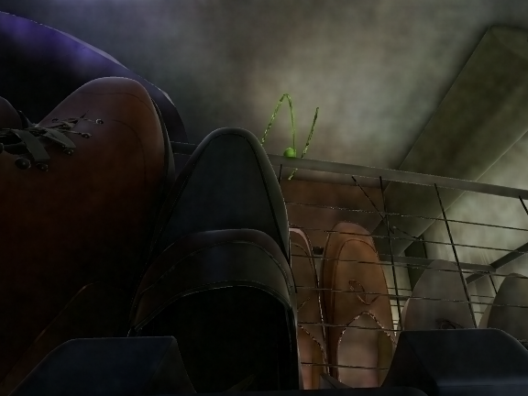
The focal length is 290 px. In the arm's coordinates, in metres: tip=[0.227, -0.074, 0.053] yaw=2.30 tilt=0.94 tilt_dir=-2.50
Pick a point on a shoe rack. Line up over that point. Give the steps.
Shoe rack: at (527, 193)
Spot straight below the gripper: (285, 382)
Error right in the image ≈ 0.296 m
Error up in the image ≈ 0.185 m
Image right, in the arm's axes = (cos(yaw), sin(yaw)) = (cos(2.30), sin(2.30)) = (-0.666, 0.746)
Image up, in the arm's axes = (-sin(yaw), cos(yaw)) = (-0.746, -0.666)
Move = error right × image right + error up × image up = 0.296 × (-0.666, 0.746) + 0.185 × (-0.746, -0.666) = (-0.335, 0.098) m
Target = tip + move = (0.227, -0.074) + (-0.335, 0.098) = (-0.108, 0.024) m
Length of the move = √((-0.335)² + 0.098²) = 0.349 m
Already lined up (within 0.02 m)? 0.349 ≥ 0.02, so no
